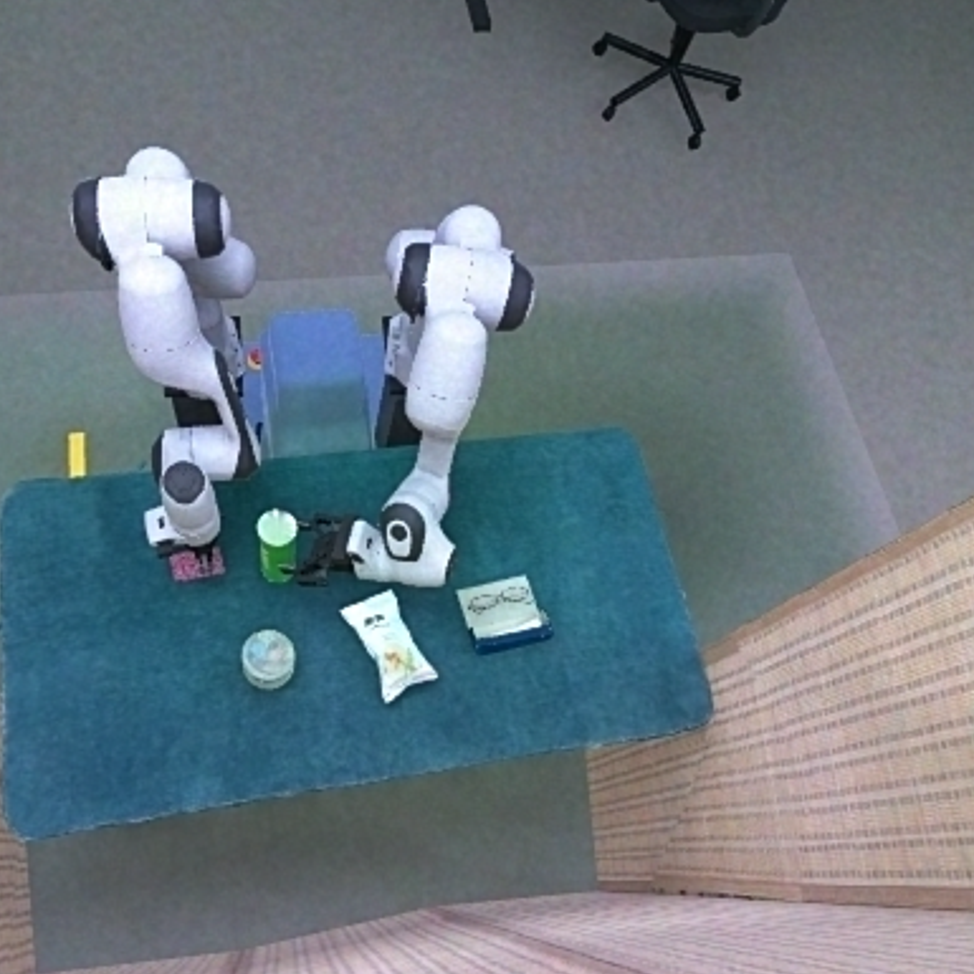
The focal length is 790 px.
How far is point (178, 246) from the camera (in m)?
1.122
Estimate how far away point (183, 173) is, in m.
1.177
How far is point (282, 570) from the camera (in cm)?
151.9
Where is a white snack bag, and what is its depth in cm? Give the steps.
Position in the image: (395, 643)
Edge pixels: (365, 599), (409, 684)
Apparent span = sqrt((409 - 365)**2 + (684 - 599)**2) = 96 px
Actual span ~ 19.8 cm
Distance from the camera = focal length * actual span / apparent span = 790 * 19.8 / 96 = 162.9 cm
